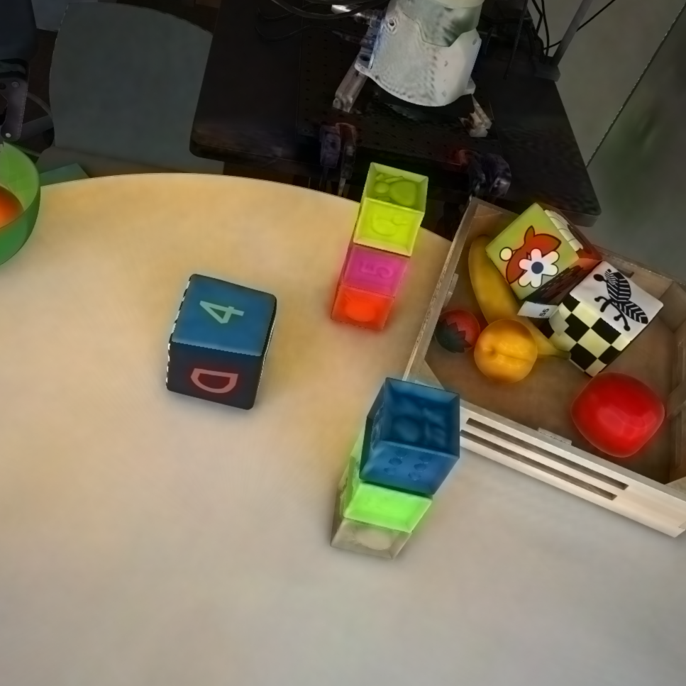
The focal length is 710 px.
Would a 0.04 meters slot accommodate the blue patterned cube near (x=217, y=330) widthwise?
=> No.
